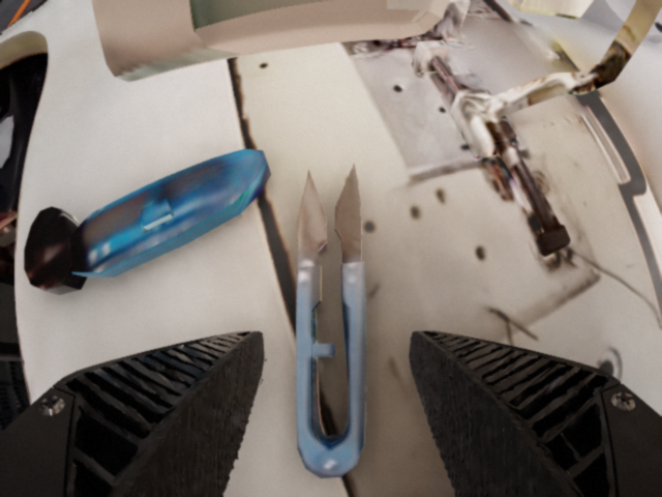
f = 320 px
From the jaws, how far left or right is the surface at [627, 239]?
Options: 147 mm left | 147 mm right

147 mm right

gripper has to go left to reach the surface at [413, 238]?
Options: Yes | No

No

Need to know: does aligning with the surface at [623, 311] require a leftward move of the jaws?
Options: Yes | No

No

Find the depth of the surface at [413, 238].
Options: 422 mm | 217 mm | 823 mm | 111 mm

111 mm

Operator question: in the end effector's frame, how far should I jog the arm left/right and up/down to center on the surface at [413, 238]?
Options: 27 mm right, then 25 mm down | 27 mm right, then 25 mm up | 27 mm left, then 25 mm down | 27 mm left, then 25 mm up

27 mm right, then 25 mm up

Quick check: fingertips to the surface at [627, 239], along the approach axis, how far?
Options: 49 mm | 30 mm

30 mm

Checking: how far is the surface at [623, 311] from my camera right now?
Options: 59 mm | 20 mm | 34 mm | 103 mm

103 mm

